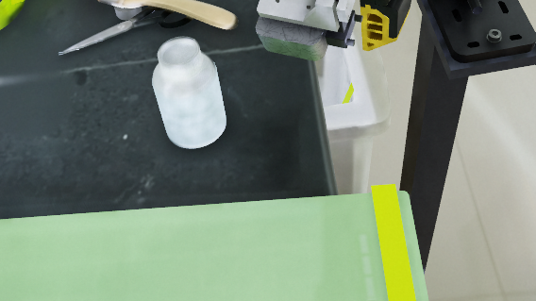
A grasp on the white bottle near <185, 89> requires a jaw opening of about 2.0 inches.
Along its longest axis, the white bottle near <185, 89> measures 3.7 inches.
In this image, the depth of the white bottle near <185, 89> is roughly 21.1 inches.
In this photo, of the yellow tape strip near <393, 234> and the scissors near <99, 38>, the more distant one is the scissors.
